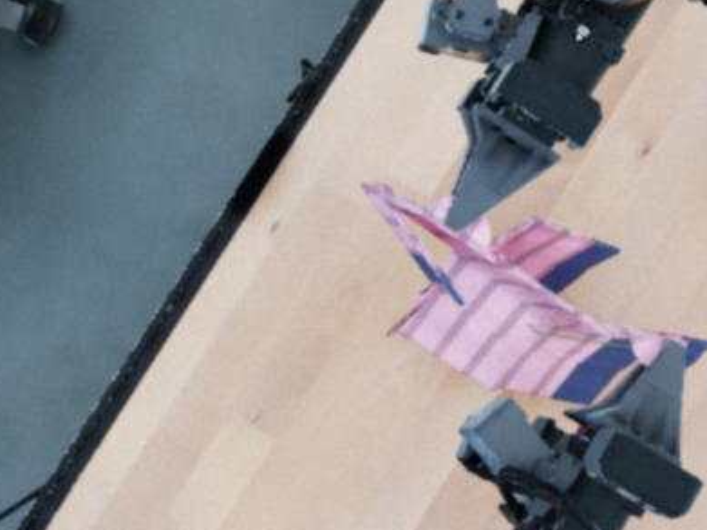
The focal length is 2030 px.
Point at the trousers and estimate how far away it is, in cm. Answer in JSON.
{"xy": [490, 313], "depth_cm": 145.6}
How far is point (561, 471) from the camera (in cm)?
121.1
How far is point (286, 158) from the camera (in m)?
1.664
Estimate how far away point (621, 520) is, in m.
1.220
